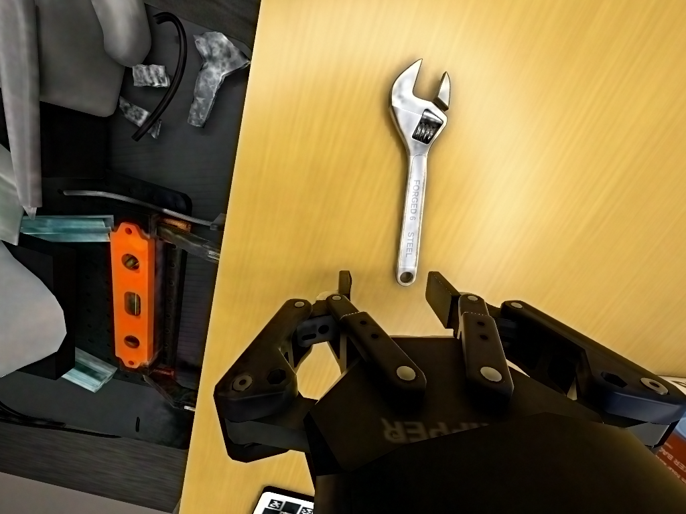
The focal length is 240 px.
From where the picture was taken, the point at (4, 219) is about 8.8 inches away.
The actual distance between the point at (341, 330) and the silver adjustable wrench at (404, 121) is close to 5.3 inches.
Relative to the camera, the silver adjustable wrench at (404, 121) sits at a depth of 5.9 inches.
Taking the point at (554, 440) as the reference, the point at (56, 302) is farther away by 8.5 inches.
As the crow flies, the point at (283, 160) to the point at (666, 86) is 10.0 inches.
